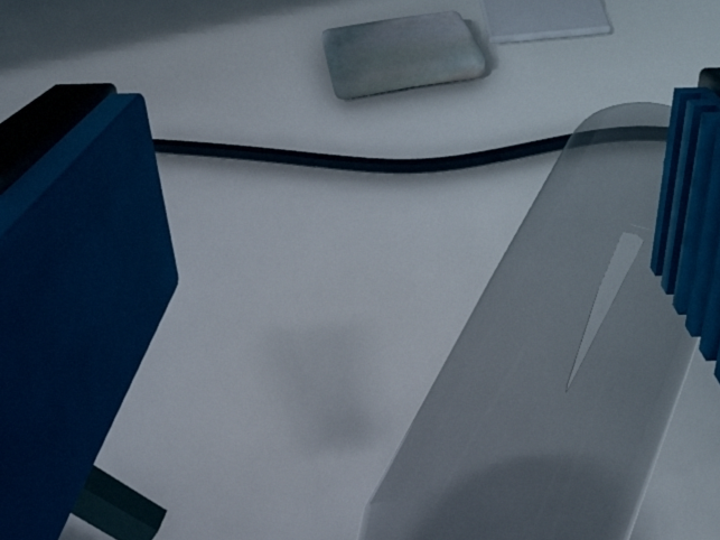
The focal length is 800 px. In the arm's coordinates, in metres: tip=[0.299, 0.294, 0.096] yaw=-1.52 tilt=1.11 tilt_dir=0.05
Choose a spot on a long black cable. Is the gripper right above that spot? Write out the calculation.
Long black cable: at (414, 168)
Spot straight below the gripper: (427, 523)
Error right in the picture ≈ 0.002 m
Error up in the picture ≈ 0.156 m
Picture right, in the arm's axes = (cos(yaw), sin(yaw)) = (cos(-1.52), sin(-1.52)) = (0.051, -0.999)
Picture up, in the arm's axes = (-sin(yaw), cos(yaw)) = (0.999, 0.051)
Move = error right · picture right + error up · picture up = 0.002 · (0.051, -0.999) + 0.156 · (0.999, 0.051) = (0.156, 0.006) m
Goal = tip + move = (0.299, 0.294) + (0.156, 0.006) = (0.455, 0.300) m
Distance to move = √(0.156² + 0.006²) = 0.156 m
Lined up (within 0.02 m)? 0.156 ≥ 0.02, so no
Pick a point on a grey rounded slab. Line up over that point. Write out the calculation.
Grey rounded slab: at (360, 63)
Spot straight below the gripper: (427, 523)
Error right in the picture ≈ -0.019 m
Error up in the picture ≈ 0.208 m
Picture right, in the arm's axes = (cos(yaw), sin(yaw)) = (cos(-1.52), sin(-1.52)) = (0.051, -0.999)
Picture up, in the arm's axes = (-sin(yaw), cos(yaw)) = (0.999, 0.051)
Move = error right · picture right + error up · picture up = -0.019 · (0.051, -0.999) + 0.208 · (0.999, 0.051) = (0.207, 0.030) m
Goal = tip + move = (0.299, 0.294) + (0.207, 0.030) = (0.506, 0.324) m
Distance to move = √(0.207² + 0.030²) = 0.209 m
Lined up to begin with (within 0.02 m)? 0.209 ≥ 0.02, so no
